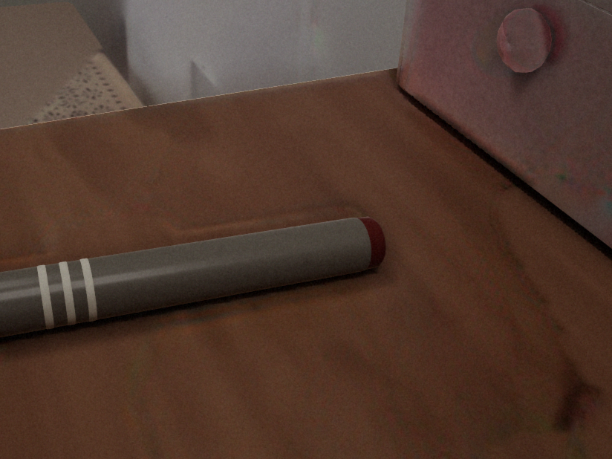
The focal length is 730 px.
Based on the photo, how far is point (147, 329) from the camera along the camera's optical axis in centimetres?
14.4

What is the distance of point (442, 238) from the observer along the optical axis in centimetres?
17.8

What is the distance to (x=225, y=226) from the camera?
0.174 m

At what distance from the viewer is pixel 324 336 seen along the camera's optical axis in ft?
0.485

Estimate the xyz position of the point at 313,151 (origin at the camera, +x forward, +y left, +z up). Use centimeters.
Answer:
(20.5, -0.2, 2.2)

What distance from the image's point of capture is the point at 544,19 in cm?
17.6

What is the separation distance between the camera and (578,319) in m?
0.160

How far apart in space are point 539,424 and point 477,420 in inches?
0.45

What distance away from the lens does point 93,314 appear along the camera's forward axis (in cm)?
13.9

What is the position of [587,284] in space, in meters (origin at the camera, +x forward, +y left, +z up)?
(0.170, -0.065, -0.013)

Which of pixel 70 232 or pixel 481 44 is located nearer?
pixel 70 232

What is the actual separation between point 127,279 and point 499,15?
0.119 meters

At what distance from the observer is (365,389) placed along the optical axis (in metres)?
0.138

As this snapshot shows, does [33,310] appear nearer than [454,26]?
Yes

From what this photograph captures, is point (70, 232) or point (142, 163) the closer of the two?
point (70, 232)

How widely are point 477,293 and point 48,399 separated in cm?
9.2

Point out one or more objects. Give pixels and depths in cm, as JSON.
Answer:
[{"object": "grey marker pen", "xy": [147, 269], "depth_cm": 14.1}]

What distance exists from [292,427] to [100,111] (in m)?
0.910
